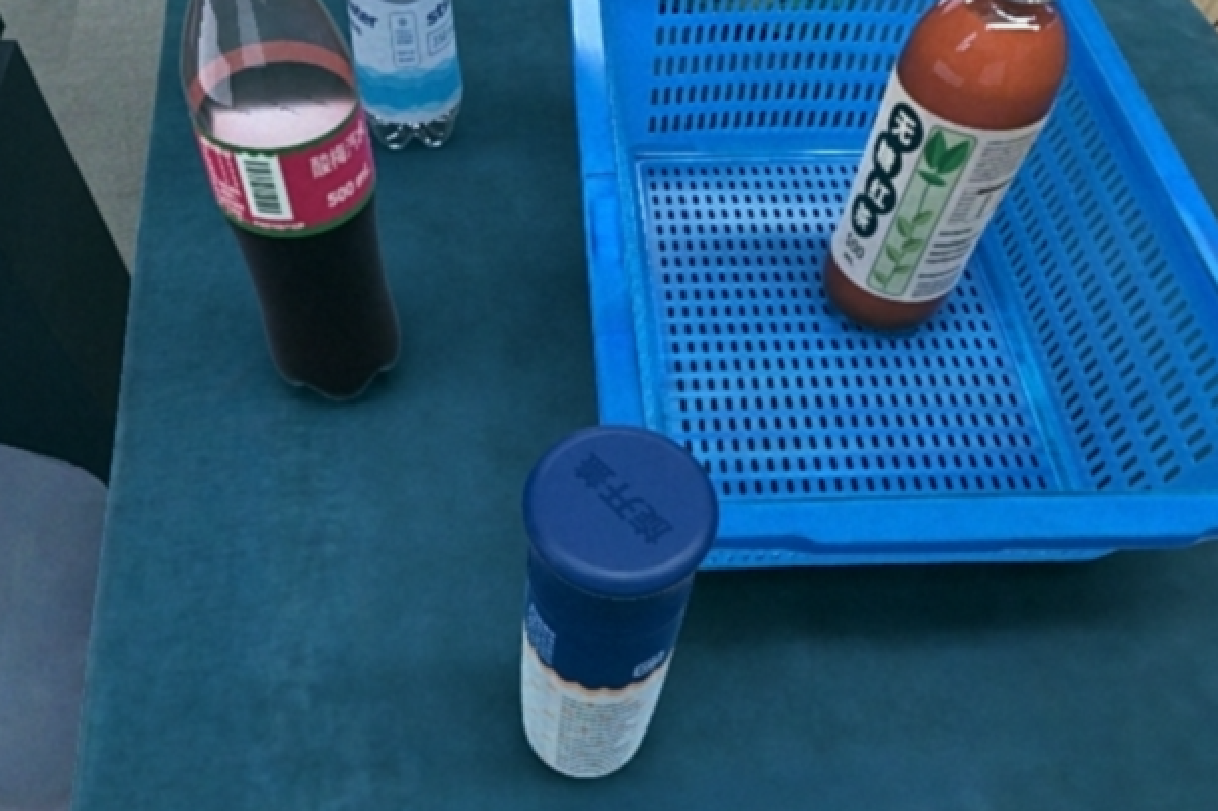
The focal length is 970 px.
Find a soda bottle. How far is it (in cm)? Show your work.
Location: (327, 266)
Edge pixels: (209, 176), (368, 136)
Span in pixels = sqrt((368 - 209)^2 + (176 - 136)^2) = 164 px
Physical span ≈ 6.1 cm
Distance = focal length * physical span / span in pixels = 970 * 6.1 / 164 = 36.1 cm
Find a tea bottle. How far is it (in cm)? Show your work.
Location: (955, 107)
Edge pixels: (878, 115), (1010, 182)
Span in pixels = sqrt((1010 - 878)^2 + (182 - 115)^2) = 148 px
Physical span ≈ 6.4 cm
Distance = focal length * physical span / span in pixels = 970 * 6.4 / 148 = 41.9 cm
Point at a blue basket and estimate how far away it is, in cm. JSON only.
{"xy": [629, 308], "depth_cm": 37.7}
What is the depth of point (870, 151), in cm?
44.1
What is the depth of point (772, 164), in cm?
57.5
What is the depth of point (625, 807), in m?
0.377
